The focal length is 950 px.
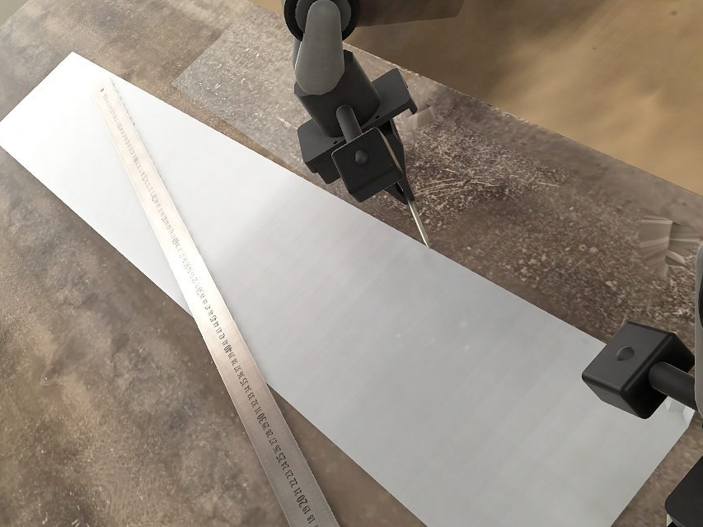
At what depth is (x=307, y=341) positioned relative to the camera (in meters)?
0.86

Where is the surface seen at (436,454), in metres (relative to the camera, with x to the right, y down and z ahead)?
(0.064, 0.144, 0.719)

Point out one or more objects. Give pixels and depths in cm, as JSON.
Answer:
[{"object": "steel ruler", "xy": [248, 394], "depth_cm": 85.5}, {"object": "light grey sheet", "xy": [366, 355], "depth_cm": 81.4}]

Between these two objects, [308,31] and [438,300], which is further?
[438,300]

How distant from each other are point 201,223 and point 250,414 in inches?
11.42

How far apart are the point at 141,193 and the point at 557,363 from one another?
0.62 m

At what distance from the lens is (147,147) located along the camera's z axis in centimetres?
121.4

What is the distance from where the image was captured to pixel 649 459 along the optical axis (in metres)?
0.63

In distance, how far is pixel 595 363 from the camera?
0.49 meters

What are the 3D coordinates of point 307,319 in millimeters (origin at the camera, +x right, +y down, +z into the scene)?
(-40, 52, 877)

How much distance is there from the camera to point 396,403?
767mm

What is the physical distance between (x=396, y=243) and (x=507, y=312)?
152 millimetres

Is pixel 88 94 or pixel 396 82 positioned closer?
pixel 396 82

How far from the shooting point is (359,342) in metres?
0.83

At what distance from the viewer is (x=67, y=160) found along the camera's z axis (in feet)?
4.28

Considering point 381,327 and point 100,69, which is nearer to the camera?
point 381,327

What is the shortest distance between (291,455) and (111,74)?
0.81 meters

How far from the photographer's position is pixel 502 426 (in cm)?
70.4
